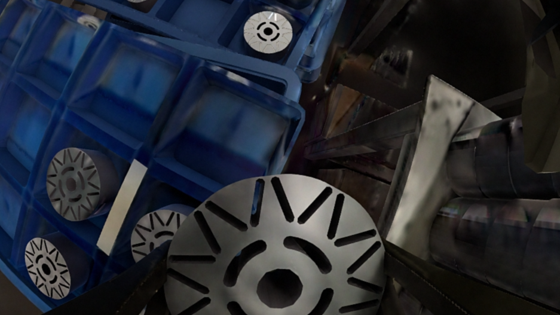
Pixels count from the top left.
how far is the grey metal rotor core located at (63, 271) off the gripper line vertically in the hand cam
down: 143 mm

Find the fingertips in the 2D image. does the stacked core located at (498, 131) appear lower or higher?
higher

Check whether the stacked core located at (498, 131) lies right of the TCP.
yes

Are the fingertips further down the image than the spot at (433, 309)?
no

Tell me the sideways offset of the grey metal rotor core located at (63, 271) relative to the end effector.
left: 218 mm

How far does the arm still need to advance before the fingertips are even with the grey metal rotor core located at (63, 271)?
about 80 mm

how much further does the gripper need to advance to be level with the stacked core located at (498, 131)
about 78 mm

